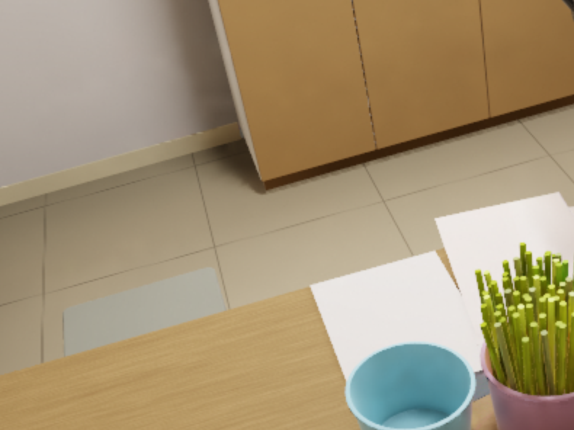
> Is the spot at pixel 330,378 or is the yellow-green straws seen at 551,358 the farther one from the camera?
The spot at pixel 330,378
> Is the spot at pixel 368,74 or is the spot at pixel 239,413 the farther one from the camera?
The spot at pixel 368,74
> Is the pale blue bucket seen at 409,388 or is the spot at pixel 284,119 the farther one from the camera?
The spot at pixel 284,119
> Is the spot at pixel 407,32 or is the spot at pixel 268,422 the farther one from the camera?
The spot at pixel 407,32
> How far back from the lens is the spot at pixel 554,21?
10.7 feet
